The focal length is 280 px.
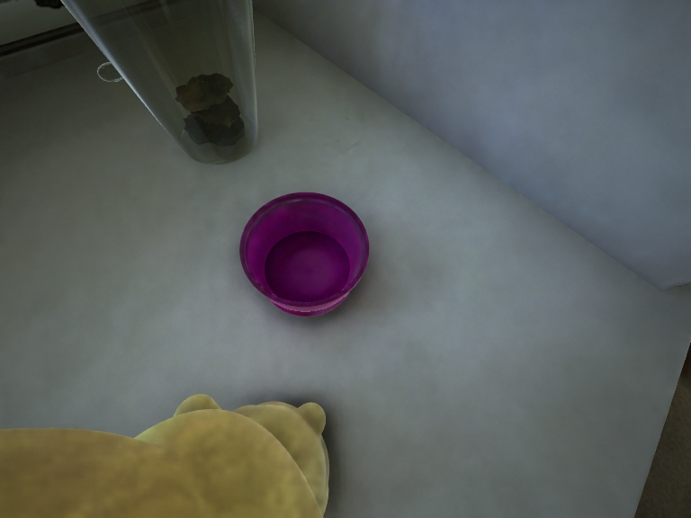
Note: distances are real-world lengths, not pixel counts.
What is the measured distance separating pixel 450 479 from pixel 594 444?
0.250 ft

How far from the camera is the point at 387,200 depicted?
0.614 ft

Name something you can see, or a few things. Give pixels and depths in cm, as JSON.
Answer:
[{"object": "purple cup", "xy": [306, 260], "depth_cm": 15.8}]

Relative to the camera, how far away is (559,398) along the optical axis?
14.3cm

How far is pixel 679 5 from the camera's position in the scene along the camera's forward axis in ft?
0.352

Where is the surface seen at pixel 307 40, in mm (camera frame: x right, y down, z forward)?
(-34, -197, 249)

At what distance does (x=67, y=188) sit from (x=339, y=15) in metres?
0.222

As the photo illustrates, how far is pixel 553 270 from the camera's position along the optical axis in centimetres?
17.6

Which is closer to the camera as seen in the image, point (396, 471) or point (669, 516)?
point (396, 471)

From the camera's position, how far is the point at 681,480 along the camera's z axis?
89.9cm

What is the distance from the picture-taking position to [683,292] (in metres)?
0.178

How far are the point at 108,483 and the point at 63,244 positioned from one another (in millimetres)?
181

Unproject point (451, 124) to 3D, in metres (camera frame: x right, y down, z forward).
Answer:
(0.078, -0.099, 0.204)

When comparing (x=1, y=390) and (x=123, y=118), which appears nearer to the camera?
(x=1, y=390)

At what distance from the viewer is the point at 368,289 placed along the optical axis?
0.522 ft

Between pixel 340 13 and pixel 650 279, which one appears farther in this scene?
pixel 340 13

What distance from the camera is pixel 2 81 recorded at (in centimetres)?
20.1

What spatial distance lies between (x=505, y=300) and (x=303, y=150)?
0.542 ft
